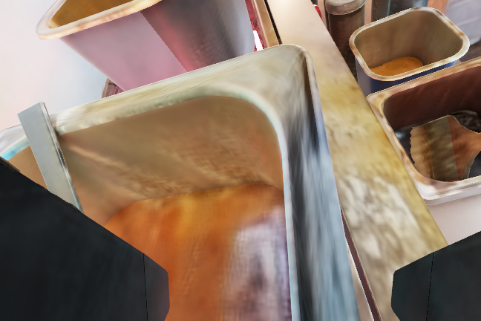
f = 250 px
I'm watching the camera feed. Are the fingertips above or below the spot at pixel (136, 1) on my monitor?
Below

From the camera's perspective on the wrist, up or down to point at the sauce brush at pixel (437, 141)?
Up

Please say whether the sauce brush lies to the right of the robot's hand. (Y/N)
Y

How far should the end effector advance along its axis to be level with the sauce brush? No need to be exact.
Around 27 cm

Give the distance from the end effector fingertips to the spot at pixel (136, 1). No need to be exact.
Around 14 cm

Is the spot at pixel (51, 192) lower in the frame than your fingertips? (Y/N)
N

